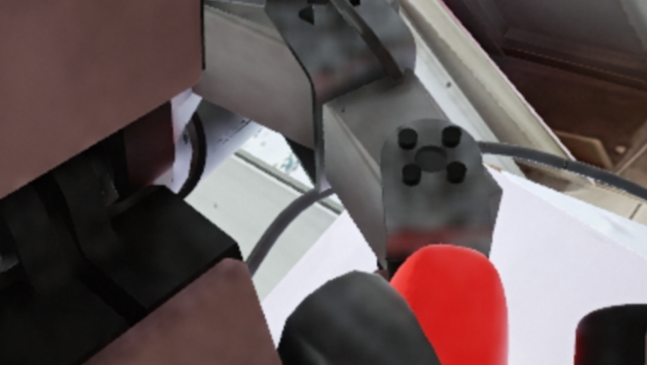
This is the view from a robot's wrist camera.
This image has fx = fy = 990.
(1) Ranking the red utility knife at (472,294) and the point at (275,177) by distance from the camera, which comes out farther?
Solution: It would be the point at (275,177).
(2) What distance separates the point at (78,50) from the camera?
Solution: About 70 millimeters from the camera.
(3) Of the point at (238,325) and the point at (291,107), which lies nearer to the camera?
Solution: The point at (238,325) is nearer.
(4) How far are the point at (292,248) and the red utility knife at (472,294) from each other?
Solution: Straight line: 388 millimeters.
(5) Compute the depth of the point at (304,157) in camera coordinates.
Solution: The camera is 232 millimeters from the point at (304,157).
